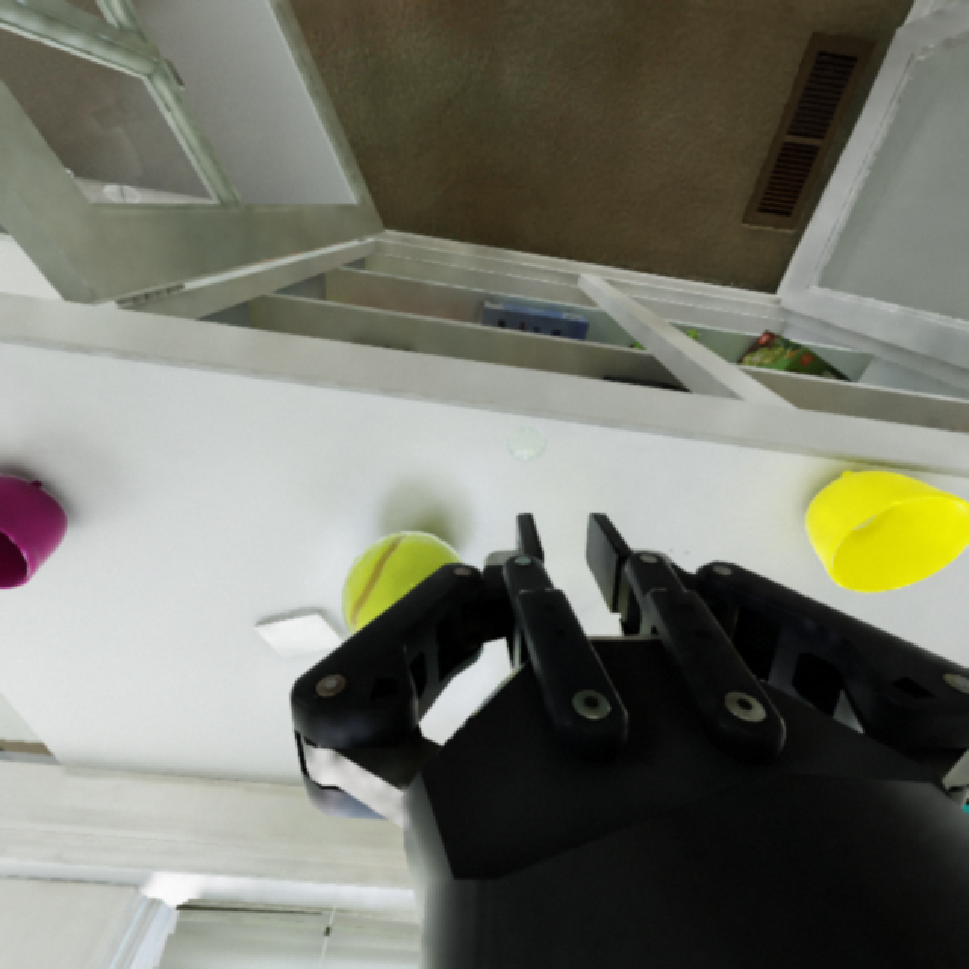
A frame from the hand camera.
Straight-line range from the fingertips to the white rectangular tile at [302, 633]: 20 cm.
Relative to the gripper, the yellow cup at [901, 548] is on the right.
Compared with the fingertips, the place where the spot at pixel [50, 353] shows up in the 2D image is higher.
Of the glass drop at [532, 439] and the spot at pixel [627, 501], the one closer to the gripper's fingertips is the glass drop at [532, 439].
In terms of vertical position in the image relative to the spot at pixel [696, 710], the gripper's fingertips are further up.
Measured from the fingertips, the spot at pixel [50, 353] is 23 cm away.
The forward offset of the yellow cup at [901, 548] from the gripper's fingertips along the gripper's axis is 4 cm.
